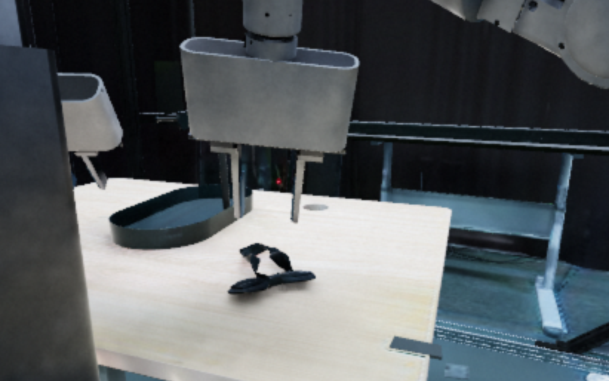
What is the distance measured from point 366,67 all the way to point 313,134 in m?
2.104

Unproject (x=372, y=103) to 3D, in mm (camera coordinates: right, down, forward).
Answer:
(382, -485, 2449)

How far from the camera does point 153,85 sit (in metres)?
2.110

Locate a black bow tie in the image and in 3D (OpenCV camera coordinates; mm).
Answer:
[268,282], at (-39, 101, 485)

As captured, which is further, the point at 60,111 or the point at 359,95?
the point at 359,95

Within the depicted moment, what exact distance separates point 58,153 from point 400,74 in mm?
2282

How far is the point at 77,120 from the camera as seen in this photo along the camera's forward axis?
545 millimetres

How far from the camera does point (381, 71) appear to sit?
2.398 m

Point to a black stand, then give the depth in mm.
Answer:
(153, 226), 724 mm

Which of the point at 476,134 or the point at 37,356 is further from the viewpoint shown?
the point at 476,134

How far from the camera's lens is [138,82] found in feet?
6.845

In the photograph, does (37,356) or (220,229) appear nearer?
(37,356)

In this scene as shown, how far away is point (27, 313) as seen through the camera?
10.25 inches

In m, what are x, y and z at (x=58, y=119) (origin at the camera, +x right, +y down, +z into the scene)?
(-0.145, -0.042, 0.272)

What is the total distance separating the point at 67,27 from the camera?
76.15 inches

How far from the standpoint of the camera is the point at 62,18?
192.4 cm

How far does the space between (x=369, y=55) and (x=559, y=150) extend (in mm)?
1264

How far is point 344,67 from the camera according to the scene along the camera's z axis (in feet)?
1.312

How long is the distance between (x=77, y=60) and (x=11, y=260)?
1991 mm
